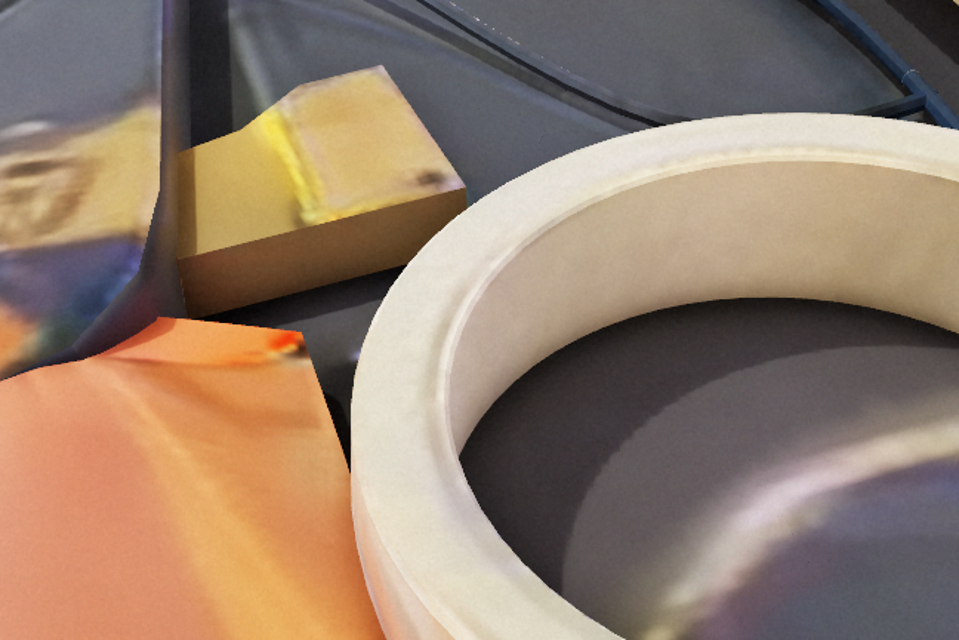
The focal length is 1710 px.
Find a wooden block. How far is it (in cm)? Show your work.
Location: (253, 237)
Endpoints: (177, 220), (442, 151)
Span in the image = √((442 − 177)² + (220 − 151)²) = 274 px
True span ≈ 3.7 cm
Depth = focal length × true span ÷ span in the image = 1710 × 3.7 ÷ 274 = 23.1 cm
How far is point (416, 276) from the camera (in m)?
0.190
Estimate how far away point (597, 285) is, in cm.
20.8
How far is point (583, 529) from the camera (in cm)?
18.8
